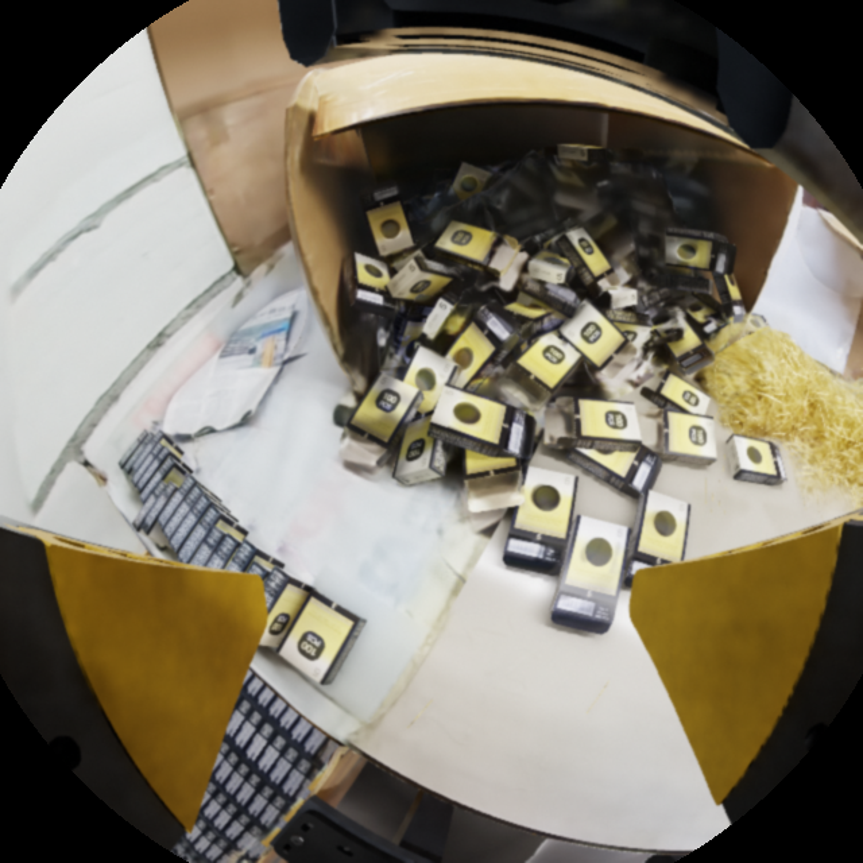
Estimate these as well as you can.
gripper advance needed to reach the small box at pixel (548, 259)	0.26 m.
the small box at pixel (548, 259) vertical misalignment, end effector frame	Up: 0.25 m.
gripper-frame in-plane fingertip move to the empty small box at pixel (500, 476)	Right: 0.06 m, up: 0.01 m.
